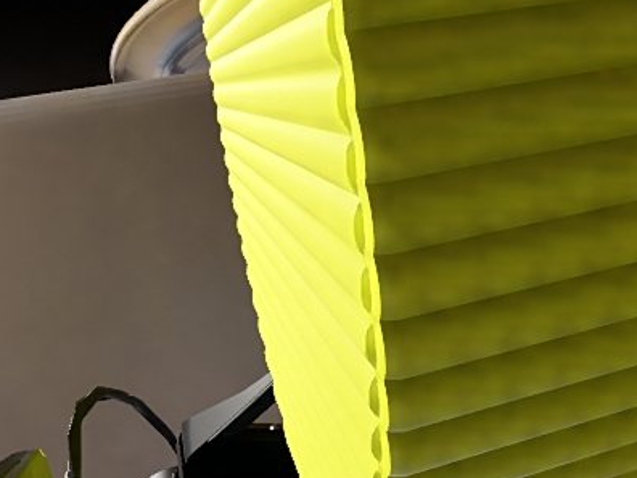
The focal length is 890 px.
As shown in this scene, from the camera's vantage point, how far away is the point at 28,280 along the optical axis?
0.600m

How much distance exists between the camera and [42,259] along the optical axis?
60.4cm

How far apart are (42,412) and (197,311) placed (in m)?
0.113

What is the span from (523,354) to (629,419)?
1.10 inches

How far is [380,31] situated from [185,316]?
1.682 ft

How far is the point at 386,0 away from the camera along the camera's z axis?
4.19 inches

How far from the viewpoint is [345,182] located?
118mm

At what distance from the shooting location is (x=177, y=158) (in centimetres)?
62.3

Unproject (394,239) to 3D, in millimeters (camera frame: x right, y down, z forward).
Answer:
(10, 0, 113)

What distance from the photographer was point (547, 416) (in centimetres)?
13.4

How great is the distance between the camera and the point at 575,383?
0.134m

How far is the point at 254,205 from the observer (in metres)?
0.261

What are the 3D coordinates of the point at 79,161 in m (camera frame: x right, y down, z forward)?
(-0.162, -0.053, 0.617)

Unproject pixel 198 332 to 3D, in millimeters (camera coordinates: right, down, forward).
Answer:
(-79, 61, 605)

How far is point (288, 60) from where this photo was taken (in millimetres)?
146
